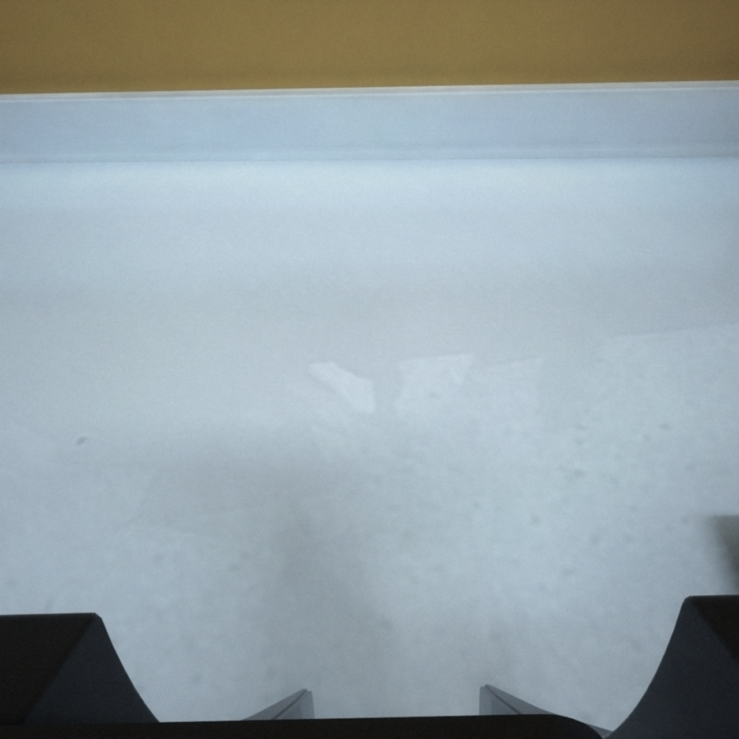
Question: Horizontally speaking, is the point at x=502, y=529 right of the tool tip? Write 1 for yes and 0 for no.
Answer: 1

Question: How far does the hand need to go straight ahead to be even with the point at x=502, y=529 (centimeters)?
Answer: The point at x=502, y=529 is 9.9 cm ahead.

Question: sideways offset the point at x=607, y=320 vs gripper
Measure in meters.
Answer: 0.127 m right, more or less.

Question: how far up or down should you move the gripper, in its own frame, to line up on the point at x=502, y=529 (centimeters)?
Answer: You'd move 2.0 cm down.

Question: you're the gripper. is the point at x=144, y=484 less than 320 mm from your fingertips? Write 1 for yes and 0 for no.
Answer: 1

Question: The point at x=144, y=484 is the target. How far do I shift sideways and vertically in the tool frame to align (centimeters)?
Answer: Shift 11.2 cm left and 1.4 cm down.

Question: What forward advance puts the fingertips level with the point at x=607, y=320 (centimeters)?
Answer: Around 21.7 cm to go.

